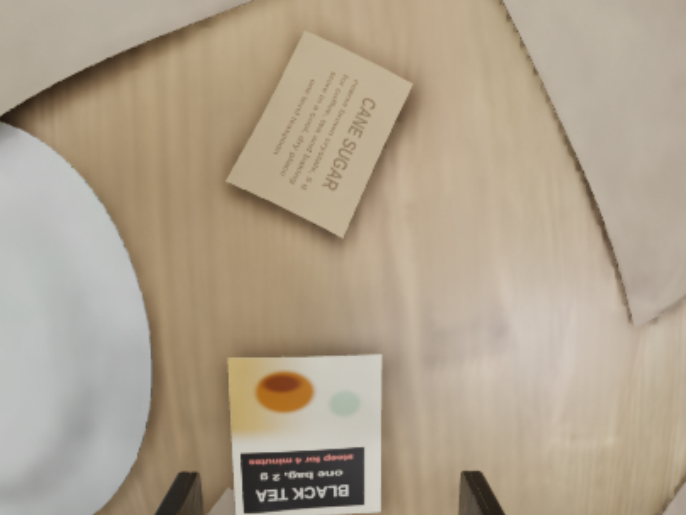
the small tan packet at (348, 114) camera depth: 17.9 cm
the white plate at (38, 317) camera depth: 17.5 cm
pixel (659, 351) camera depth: 19.6 cm
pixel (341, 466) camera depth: 19.0 cm
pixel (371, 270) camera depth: 18.9 cm
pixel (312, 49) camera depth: 17.8 cm
